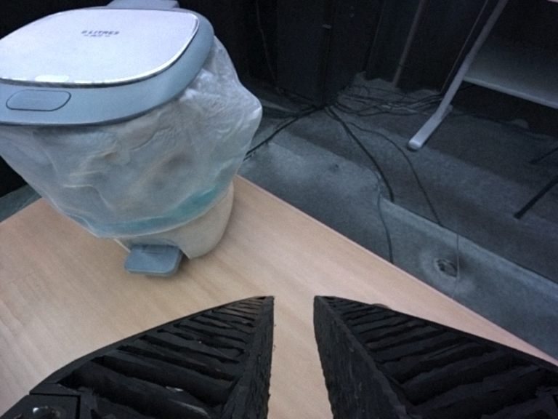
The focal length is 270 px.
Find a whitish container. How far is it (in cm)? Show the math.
Position in the image: (192, 134)
Edges: (47, 202), (260, 102)
Size in pixels = √((260 − 47)² + (202 − 102)²) = 235 px
Physical size ≈ 22.4 cm
Depth = focal length × physical size ÷ size in pixels = 270 × 22.4 ÷ 235 = 25.7 cm
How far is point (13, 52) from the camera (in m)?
0.216
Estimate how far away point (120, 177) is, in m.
0.218
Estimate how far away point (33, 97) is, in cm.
18.6
